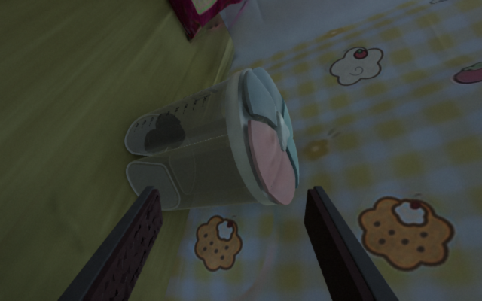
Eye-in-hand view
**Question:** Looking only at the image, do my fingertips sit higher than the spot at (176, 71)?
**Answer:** No.

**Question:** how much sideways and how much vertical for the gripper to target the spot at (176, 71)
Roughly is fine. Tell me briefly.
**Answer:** That's 9 cm to the left and 4 cm up.

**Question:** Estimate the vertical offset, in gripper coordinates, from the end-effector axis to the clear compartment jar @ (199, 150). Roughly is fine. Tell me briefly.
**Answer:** Shift 1 cm down.

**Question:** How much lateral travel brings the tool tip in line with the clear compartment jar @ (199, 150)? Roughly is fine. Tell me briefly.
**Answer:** 3 cm to the left, more or less.

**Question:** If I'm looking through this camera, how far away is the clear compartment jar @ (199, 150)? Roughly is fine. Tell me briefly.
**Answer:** I'd estimate 21 cm.

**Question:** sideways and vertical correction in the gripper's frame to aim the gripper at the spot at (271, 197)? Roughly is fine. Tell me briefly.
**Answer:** Move 3 cm to the right and 5 cm down.

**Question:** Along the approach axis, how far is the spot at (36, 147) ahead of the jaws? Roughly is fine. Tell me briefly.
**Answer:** Around 8 cm forward.

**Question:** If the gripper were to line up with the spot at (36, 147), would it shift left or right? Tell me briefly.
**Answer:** left

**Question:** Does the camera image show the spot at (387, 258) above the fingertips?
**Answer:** No.

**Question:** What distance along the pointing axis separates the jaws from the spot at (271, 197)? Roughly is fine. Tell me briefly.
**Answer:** 8 cm.

